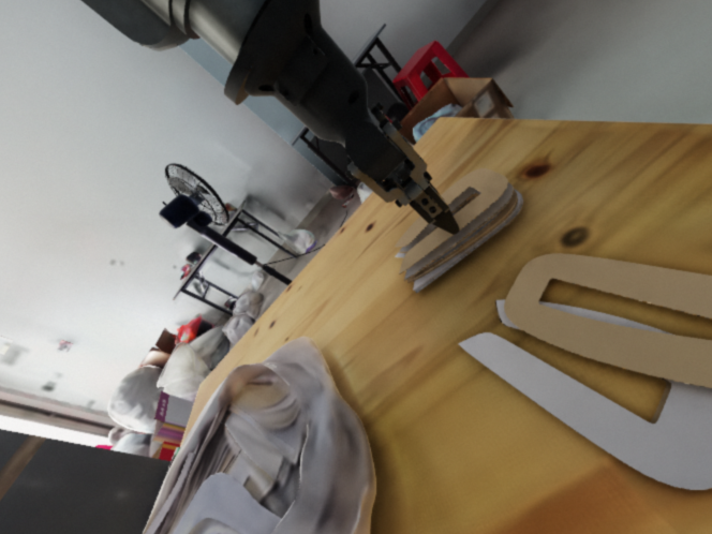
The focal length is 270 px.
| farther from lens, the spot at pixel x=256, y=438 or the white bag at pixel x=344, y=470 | The spot at pixel x=256, y=438. |
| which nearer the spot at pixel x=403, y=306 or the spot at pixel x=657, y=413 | The spot at pixel x=657, y=413. |
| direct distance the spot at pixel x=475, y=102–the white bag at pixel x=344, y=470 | 1.47 meters. |
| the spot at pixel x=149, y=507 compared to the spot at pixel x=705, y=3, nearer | The spot at pixel x=149, y=507. |
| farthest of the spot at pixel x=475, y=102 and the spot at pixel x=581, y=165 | The spot at pixel x=475, y=102. |
